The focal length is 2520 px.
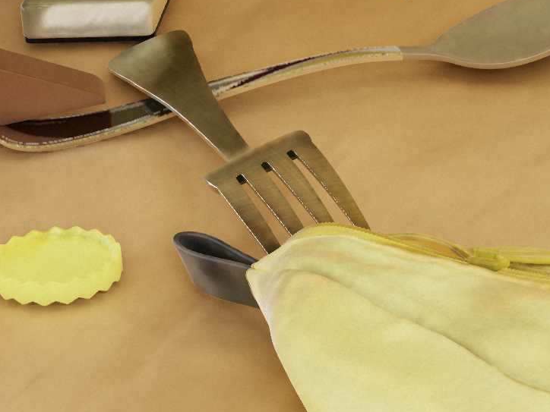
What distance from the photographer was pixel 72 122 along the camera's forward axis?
689mm

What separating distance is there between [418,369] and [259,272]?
0.240ft

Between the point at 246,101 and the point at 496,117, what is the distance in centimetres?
7.1

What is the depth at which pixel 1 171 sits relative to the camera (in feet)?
2.188

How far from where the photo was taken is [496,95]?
2.273 ft

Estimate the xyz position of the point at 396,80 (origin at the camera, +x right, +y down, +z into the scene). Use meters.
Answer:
(0.034, -0.035, 0.708)

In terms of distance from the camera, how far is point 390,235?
554 millimetres

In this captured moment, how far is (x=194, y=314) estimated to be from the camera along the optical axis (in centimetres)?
58.1

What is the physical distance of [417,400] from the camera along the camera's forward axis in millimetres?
470

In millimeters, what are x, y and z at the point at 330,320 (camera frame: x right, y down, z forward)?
(11, 23, 497)

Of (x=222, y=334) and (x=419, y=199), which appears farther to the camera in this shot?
(x=419, y=199)

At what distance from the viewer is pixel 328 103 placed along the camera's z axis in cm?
69.5

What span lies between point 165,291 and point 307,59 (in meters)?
0.126

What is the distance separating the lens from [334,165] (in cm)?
65.6

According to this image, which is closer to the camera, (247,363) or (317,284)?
(317,284)

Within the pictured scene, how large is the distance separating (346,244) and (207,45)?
22.7cm

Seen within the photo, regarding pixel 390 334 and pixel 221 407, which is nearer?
pixel 390 334
